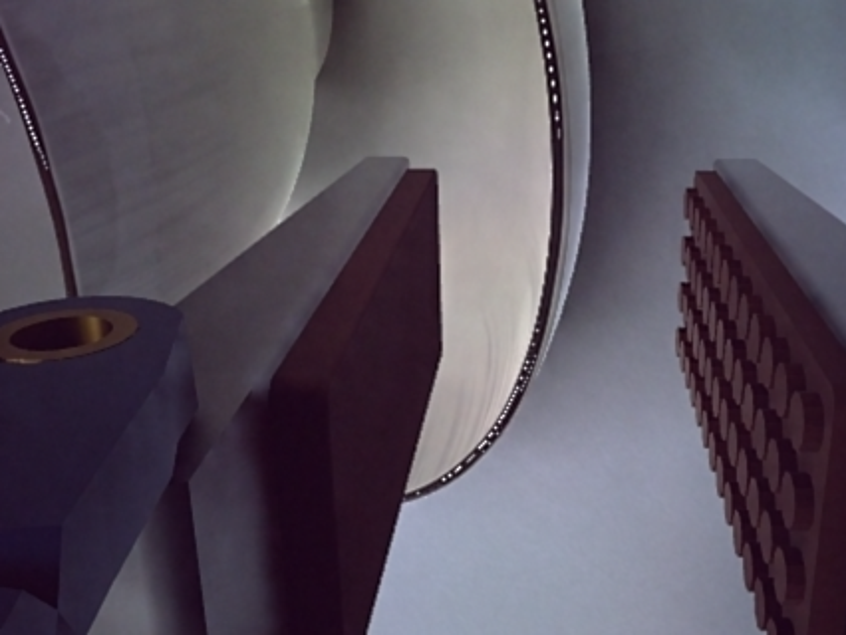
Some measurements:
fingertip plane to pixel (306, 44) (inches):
1.9
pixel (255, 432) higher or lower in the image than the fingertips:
lower
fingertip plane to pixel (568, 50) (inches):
0.8
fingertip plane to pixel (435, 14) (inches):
2.7
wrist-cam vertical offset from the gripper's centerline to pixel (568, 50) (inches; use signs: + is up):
+0.8
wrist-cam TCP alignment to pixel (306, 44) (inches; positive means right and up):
(-1.4, +0.7)
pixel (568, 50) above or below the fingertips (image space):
above
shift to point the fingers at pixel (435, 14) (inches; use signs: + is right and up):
(-0.8, +0.8)
